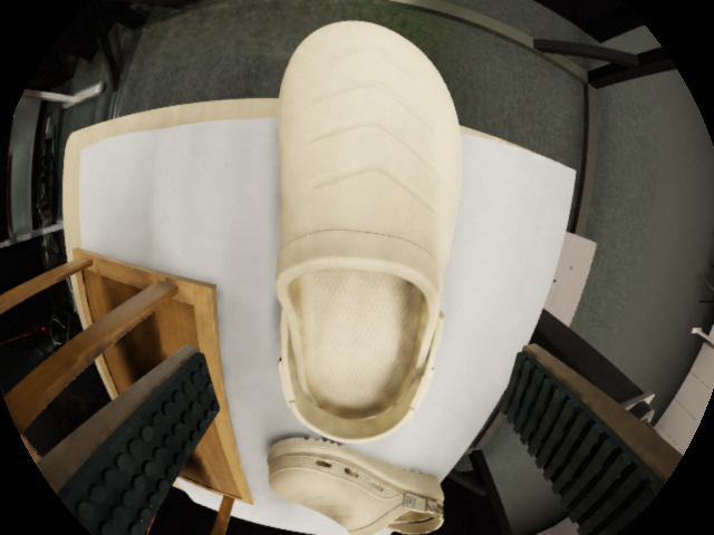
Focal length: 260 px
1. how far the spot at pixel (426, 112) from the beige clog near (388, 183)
0.044 m
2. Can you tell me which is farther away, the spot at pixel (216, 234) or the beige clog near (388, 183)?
The spot at pixel (216, 234)
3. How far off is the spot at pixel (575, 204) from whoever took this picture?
0.765 m
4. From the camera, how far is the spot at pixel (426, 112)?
0.102 m
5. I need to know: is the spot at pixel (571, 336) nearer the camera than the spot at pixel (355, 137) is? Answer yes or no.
No
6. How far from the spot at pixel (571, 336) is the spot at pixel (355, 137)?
0.520 m
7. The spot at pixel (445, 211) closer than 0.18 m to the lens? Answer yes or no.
Yes
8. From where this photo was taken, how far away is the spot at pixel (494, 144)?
0.159 m
